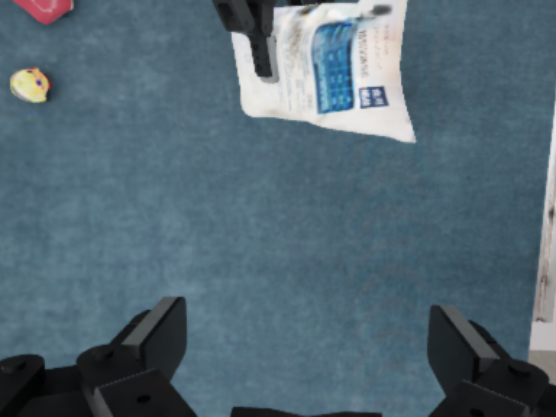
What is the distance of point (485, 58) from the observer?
444mm

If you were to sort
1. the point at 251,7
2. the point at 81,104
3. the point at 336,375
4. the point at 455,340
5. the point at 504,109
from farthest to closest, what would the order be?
the point at 336,375 → the point at 81,104 → the point at 504,109 → the point at 251,7 → the point at 455,340

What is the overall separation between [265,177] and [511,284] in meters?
0.318

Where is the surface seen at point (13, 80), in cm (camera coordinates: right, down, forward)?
(-28.2, -13.7, 44.7)

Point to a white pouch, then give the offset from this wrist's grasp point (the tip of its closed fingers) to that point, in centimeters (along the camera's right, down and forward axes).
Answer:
(333, 60), offset (3.2, -15.2, 15.9)

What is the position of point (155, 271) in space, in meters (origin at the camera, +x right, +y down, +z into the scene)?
(-0.150, 0.077, 0.511)

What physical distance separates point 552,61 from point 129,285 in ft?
1.800

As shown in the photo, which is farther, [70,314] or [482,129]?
[70,314]

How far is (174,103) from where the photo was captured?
0.475m

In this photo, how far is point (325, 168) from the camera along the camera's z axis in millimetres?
476

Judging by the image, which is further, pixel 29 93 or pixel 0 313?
pixel 0 313

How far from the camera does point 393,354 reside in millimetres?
508

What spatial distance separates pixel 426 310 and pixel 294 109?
0.993 ft

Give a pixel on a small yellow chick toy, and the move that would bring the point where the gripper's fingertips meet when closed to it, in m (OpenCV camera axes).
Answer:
(35, 89), offset (-0.274, -0.170, 0.304)

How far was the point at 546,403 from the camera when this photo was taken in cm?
9.3

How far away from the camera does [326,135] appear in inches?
18.47

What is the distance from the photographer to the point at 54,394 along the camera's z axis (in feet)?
0.315

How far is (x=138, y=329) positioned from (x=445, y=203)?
42.6 cm

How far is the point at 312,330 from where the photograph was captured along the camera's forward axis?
1.674 ft
